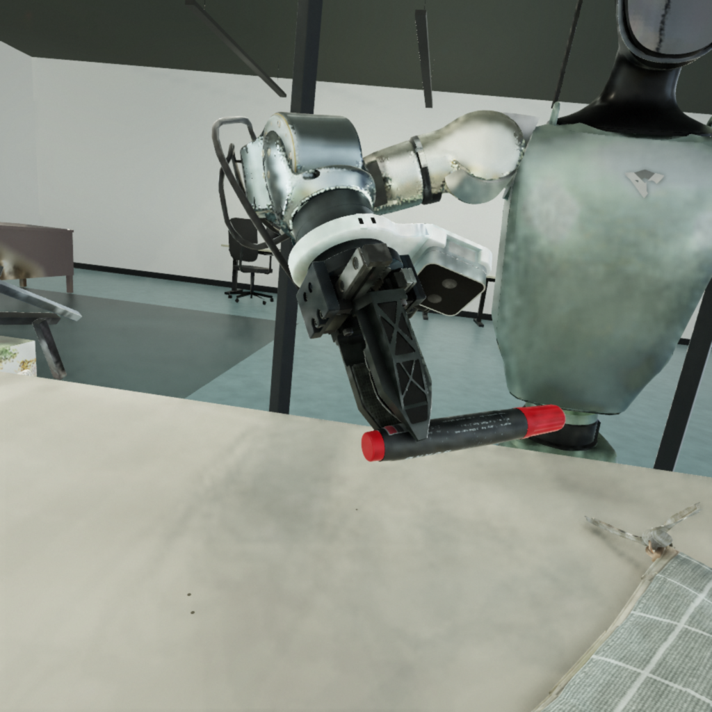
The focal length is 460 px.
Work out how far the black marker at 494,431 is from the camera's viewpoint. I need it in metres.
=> 0.248m
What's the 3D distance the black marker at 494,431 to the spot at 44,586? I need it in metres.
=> 0.230m
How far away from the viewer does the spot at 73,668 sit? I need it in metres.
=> 0.173m
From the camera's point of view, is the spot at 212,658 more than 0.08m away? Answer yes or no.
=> Yes
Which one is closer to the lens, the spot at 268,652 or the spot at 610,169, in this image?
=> The spot at 268,652
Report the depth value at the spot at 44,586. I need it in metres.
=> 0.209m
